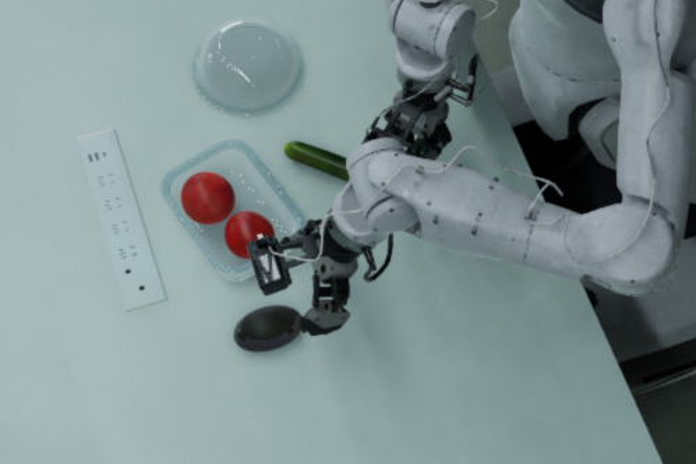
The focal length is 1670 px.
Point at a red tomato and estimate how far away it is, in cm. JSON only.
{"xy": [212, 197], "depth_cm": 236.6}
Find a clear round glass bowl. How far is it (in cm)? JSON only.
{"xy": [258, 75], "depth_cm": 248.6}
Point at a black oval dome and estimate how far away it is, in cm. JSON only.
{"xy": [272, 329], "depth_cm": 229.9}
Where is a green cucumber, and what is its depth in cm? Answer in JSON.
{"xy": [325, 166], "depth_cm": 244.9}
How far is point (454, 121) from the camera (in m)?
2.533
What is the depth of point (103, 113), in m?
2.506
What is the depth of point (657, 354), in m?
2.871
